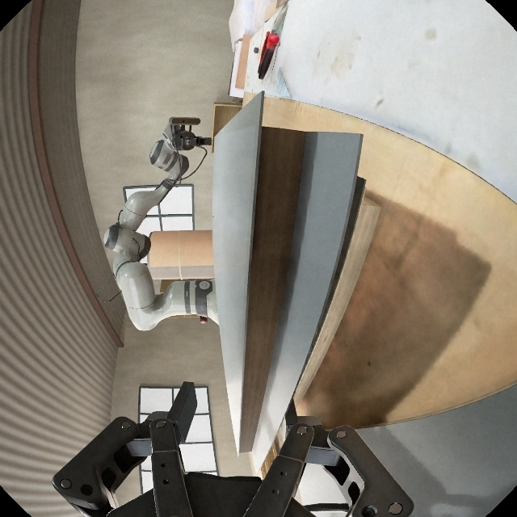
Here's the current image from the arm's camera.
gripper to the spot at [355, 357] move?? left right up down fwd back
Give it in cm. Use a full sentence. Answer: The TCP reaches the spot at [355, 357] after a tool-frame translation of 9.4 cm to the right, 0.3 cm up and 3.3 cm forward.
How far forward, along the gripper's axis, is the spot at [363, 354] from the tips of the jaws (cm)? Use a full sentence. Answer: Projected onto the approach axis, the distance from the fingertips to the spot at [363, 354] comes to 2.3 cm.
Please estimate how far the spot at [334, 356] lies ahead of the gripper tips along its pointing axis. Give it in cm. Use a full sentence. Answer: The approach-axis offset between the TCP and the spot at [334, 356] is 6.6 cm.
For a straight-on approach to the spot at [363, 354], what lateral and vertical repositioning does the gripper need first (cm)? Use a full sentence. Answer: For a straight-on approach to the spot at [363, 354], shift the end effector 9.6 cm to the right and 1.2 cm up.
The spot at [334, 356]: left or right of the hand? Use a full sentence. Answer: Compared with the jaws, the spot at [334, 356] is off to the right.
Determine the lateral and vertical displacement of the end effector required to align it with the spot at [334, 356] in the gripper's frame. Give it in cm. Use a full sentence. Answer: The in-plane displacement from the gripper axis to the spot at [334, 356] amounts to 8.7 cm to the right and 1.4 cm down.
